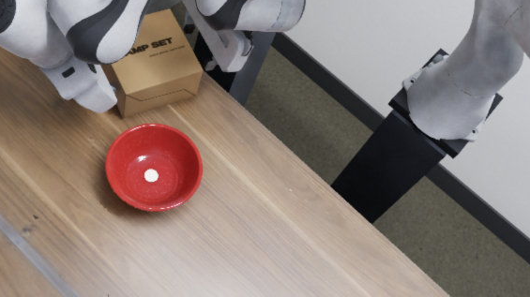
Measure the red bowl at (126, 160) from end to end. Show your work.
Physical size: about 16.3 cm
Edges: (105, 167), (202, 167)
Size in the image = 202 - 105 = 97 px
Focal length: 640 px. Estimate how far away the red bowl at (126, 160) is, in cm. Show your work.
Distance from the camera = focal length * physical size / size in the image = 640 * 16.3 / 97 = 107.5 cm
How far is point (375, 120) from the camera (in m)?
2.304
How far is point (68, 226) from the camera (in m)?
1.046
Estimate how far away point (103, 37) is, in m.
0.863
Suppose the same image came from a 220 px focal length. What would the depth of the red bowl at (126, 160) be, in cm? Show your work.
Distance from the camera = focal length * physical size / size in the image = 220 * 16.3 / 97 = 37.0 cm
